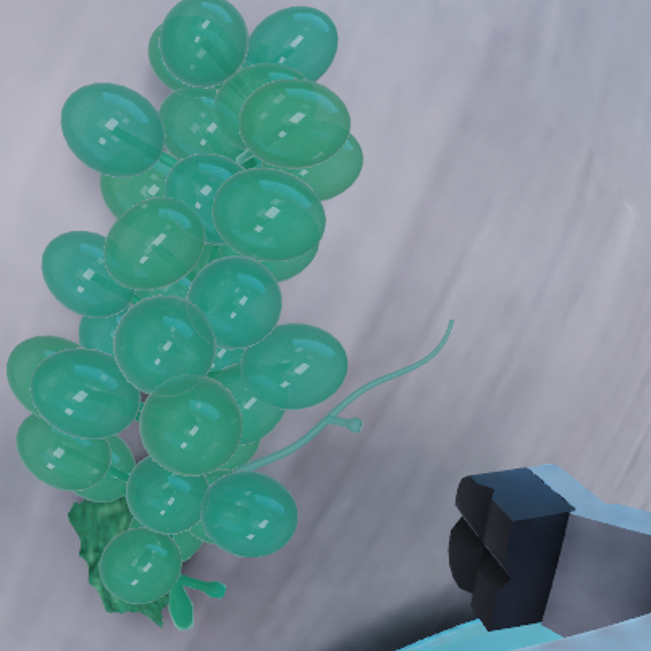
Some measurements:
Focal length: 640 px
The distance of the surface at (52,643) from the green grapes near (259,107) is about 0.166 m.
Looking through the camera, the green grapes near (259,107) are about 0.103 m away.
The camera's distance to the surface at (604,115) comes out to 0.166 m.
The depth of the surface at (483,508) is 0.085 m.
